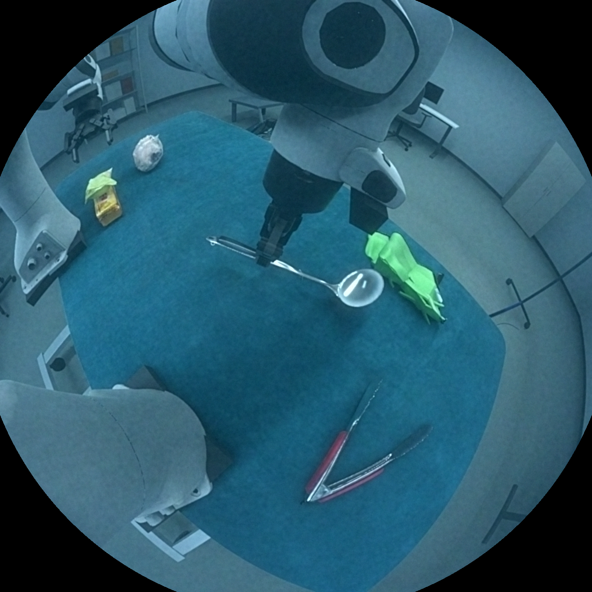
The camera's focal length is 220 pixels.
In three-dimensional space, how far apart are the pale yellow-green packet at <97, 188> and the yellow snack packet at <110, 212> in mm? 74
please estimate depth for the yellow snack packet at <110, 212>
I need it in mm. 333
What depth would a depth sensor at the camera report for the pale yellow-green packet at <97, 188> in mm? 301
Do you think the surface at <454, 420> or the surface at <268, 460> is closer to the camera? surface at <268, 460>
How far would I have to move to get from the silver ladle at <351, 292> to the surface at <175, 308> in a straight line in mm? 277
please estimate depth for the silver ladle at <351, 292>
I need it in mm. 342
Compute the depth of the lime green cloth at <413, 279> in camera coordinates. I need it in mm. 384
How far would I have to move to get from the surface at <440, 396> to the lime green cloth at <413, 279> in a straight line in mm? 229
